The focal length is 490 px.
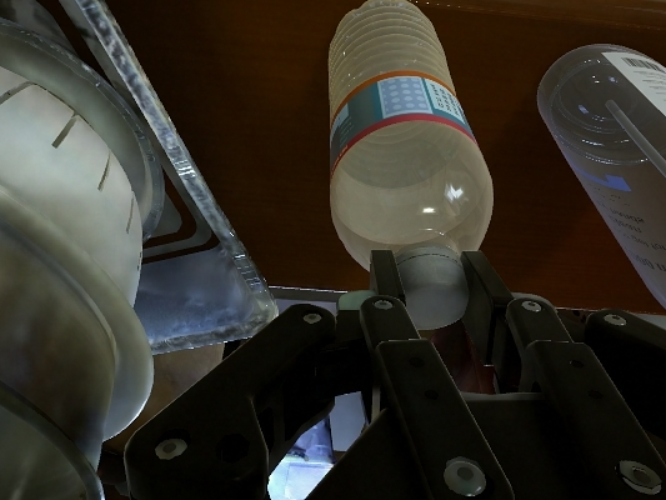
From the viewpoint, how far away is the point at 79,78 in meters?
0.31

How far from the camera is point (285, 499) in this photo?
5.896 ft

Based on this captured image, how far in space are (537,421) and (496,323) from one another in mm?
45

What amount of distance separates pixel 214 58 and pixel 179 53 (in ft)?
0.07

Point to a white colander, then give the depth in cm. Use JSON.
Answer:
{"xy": [53, 199], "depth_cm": 22.1}

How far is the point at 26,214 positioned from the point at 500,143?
0.968 feet

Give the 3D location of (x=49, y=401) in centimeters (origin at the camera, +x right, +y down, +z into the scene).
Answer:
(-10.3, 5.5, 17.9)

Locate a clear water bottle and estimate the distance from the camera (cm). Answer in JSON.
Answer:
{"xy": [415, 131], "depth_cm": 17.5}

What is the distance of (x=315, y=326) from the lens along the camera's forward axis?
0.376 feet

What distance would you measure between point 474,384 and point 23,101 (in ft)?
5.63

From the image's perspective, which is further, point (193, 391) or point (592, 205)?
point (592, 205)

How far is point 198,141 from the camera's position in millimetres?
351

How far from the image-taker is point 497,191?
1.253 ft

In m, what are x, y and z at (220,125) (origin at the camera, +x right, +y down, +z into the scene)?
(-0.078, -0.086, 0.342)

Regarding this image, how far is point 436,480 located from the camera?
70 mm

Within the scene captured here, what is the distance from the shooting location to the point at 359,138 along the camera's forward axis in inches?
7.36

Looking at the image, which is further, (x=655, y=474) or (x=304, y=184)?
(x=304, y=184)

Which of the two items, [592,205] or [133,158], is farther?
[592,205]

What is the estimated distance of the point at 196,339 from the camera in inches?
15.91
